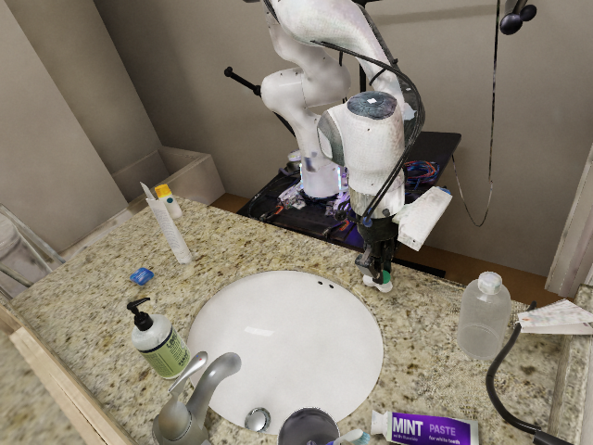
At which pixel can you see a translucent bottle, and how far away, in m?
[475,310], 0.496 m

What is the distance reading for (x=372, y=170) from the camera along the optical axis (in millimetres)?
500

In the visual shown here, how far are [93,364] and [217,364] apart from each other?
335mm

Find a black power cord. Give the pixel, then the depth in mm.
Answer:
[516, 423], 290 mm

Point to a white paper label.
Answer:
[561,315]

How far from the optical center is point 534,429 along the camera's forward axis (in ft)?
0.919

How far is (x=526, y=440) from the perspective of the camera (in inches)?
18.20

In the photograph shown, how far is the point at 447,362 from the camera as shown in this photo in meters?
0.565

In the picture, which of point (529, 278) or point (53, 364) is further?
point (529, 278)

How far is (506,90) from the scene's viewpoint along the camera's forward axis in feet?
4.339

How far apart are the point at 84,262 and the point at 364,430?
894 mm

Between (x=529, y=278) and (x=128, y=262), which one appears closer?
(x=128, y=262)

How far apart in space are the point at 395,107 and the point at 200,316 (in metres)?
0.618

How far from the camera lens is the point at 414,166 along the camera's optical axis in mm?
1223

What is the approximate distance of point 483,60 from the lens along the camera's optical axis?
1.309 m

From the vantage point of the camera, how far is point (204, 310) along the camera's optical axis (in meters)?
0.812

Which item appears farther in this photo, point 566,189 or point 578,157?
point 566,189

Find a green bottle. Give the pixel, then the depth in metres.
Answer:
(162, 356), 0.598 metres

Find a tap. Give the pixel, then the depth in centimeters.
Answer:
(205, 383), 54.1 centimeters

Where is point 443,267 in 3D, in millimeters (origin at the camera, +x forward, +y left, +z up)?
(1870, -797, -244)

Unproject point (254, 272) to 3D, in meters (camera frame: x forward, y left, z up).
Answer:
(0.842, 0.103, -0.121)

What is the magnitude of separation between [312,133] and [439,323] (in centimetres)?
61.8
